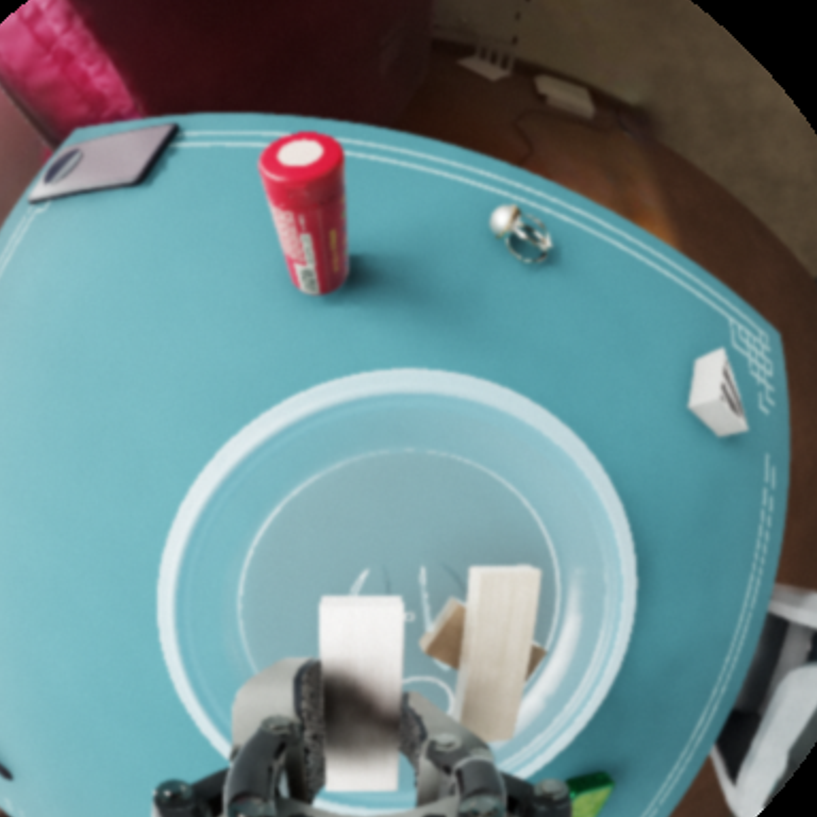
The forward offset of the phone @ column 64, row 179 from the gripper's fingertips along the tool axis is 4 cm.
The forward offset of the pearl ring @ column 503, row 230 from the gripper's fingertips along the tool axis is 3 cm.
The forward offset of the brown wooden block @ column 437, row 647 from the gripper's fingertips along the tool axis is 3 cm.
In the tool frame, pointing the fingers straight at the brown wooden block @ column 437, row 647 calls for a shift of 4 cm right and 1 cm up.
